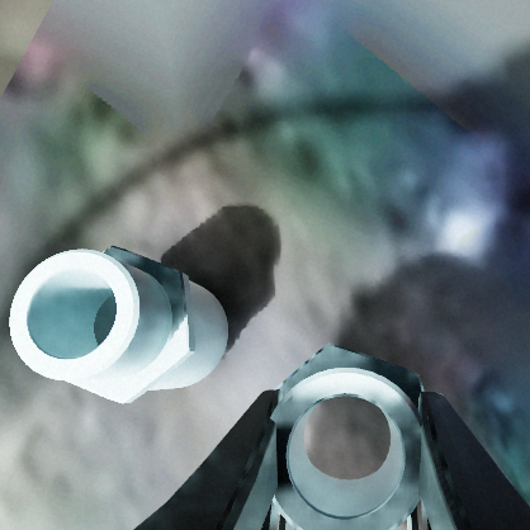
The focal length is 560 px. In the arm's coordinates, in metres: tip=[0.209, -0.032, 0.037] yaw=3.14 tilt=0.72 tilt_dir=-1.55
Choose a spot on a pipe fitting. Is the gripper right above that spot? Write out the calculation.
Pipe fitting: pixel (161, 339)
Where the gripper would land: (353, 403)
Error right in the picture ≈ -0.041 m
Error up in the picture ≈ 0.015 m
Picture right, in the arm's axes = (cos(yaw), sin(yaw)) = (cos(3.14), sin(3.14)) = (-1.000, 0.002)
Picture up, in the arm's axes = (-sin(yaw), cos(yaw)) = (-0.002, -1.000)
Move = error right × picture right + error up × picture up = -0.041 × (-1.000, 0.002) + 0.015 × (-0.002, -1.000) = (0.041, -0.015) m
New position = tip + move = (0.209, -0.032) + (0.041, -0.015) = (0.250, -0.047) m
Length of the move = √(0.041² + (-0.015)²) = 0.044 m
Lined up (within 0.02 m)? 0.044 ≥ 0.02, so no
